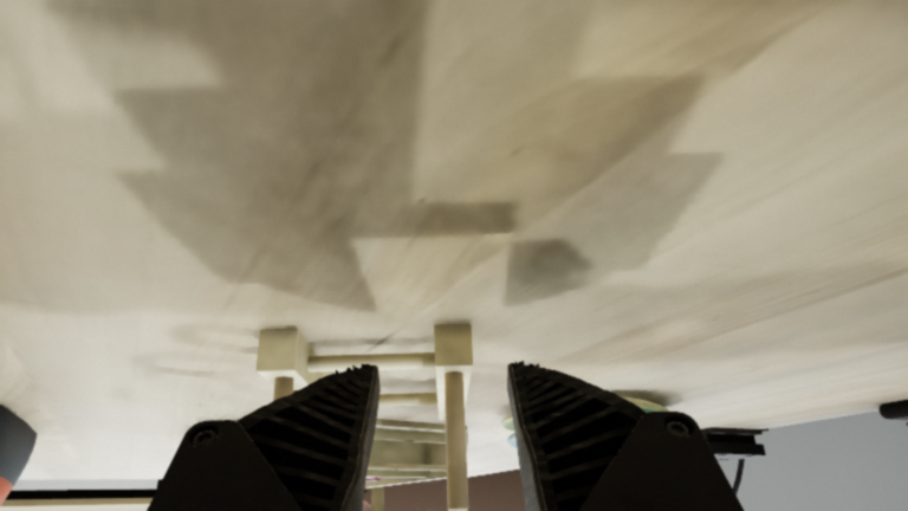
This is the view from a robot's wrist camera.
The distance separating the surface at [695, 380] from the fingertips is 21 cm.
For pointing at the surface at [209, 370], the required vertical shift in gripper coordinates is down.
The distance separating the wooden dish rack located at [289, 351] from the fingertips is 6 cm.
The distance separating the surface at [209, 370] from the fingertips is 14 cm.
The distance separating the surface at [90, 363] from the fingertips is 17 cm.
